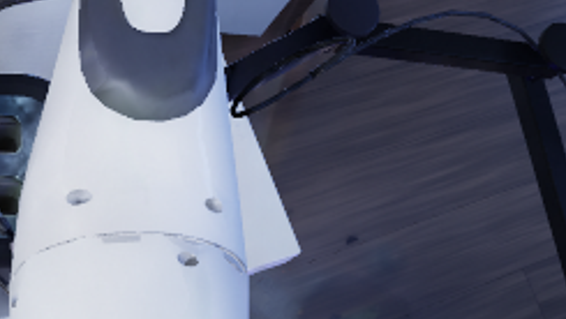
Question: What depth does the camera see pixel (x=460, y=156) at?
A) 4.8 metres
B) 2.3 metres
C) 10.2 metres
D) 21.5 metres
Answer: B) 2.3 metres

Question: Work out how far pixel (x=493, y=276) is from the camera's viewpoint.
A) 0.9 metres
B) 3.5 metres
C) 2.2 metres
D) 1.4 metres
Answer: C) 2.2 metres

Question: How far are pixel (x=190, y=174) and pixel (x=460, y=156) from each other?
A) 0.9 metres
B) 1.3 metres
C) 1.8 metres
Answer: C) 1.8 metres

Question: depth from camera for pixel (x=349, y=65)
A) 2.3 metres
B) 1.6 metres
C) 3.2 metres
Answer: A) 2.3 metres

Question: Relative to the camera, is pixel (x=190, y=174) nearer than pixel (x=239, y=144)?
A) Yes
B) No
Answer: A) Yes

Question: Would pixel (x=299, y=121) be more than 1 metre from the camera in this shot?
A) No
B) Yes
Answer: B) Yes

